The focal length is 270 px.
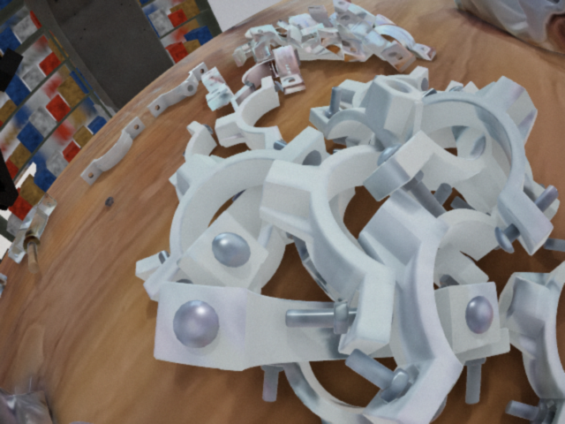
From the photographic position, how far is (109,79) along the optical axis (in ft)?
1.510

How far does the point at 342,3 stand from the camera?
0.201 meters

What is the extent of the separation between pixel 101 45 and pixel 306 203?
0.634m

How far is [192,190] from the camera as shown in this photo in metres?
0.101

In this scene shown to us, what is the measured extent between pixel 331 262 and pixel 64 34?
0.669 metres

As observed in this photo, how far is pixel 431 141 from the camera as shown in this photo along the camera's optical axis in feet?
0.234

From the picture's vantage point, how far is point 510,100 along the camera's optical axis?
0.210 ft

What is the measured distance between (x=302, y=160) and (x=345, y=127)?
4.0 centimetres

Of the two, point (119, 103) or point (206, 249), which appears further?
point (119, 103)

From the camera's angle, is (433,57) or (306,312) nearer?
(306,312)

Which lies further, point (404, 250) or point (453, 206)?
point (453, 206)

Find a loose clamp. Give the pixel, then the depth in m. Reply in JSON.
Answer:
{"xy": [420, 52], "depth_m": 0.174}

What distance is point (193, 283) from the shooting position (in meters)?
0.095

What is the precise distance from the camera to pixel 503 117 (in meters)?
0.065

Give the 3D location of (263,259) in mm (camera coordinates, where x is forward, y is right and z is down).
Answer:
(74, -5, 13)

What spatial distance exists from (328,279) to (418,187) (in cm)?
3.9

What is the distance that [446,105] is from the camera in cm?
8.7

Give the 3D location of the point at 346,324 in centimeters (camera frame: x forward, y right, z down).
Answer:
(6.0, 1.6, 2.7)
